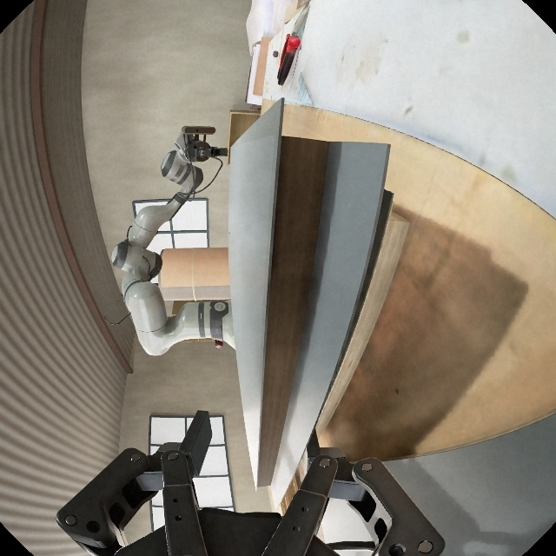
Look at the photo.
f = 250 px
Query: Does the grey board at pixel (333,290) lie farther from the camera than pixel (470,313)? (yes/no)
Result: no
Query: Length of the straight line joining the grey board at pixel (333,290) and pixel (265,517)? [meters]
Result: approximately 0.088 m
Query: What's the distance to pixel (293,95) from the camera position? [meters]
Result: approximately 0.365 m
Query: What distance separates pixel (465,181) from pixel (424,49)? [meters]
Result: approximately 0.094 m
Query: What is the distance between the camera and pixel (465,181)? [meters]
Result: approximately 0.096 m
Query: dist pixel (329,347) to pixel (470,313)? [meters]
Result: approximately 0.080 m
